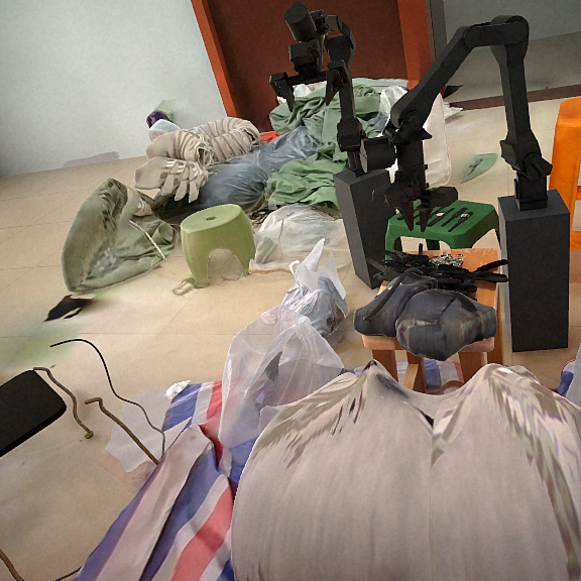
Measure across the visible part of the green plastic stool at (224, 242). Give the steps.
True span ≈ 29.1 cm
Opposite edges: (183, 254), (255, 234)
Span in pixels = √((255 − 183)² + (254 − 234)²) = 75 px
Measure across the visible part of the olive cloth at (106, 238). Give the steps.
True span ≈ 37.4 cm
Opposite edges: (82, 203), (133, 277)
Span in pixels = √((133 − 82)² + (277 − 203)²) = 90 px
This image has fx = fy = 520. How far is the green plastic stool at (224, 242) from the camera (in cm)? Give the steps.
Distance from the camera = focal length × true span ÷ span in pixels = 520 × 29.1 ÷ 75 = 201.8 cm
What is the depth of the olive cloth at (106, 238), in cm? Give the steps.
Distance from the camera = focal length × true span ÷ span in pixels = 520 × 37.4 ÷ 90 = 216.1 cm
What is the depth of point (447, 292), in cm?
89.7
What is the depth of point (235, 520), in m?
0.809
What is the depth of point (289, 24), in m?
1.197
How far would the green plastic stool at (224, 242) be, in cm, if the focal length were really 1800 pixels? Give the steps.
Distance from the camera = focal length × true span ÷ span in pixels = 1800 × 29.1 ÷ 75 = 698.4 cm
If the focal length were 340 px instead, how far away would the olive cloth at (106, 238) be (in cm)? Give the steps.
Distance from the camera = focal length × true span ÷ span in pixels = 340 × 37.4 ÷ 90 = 141.3 cm
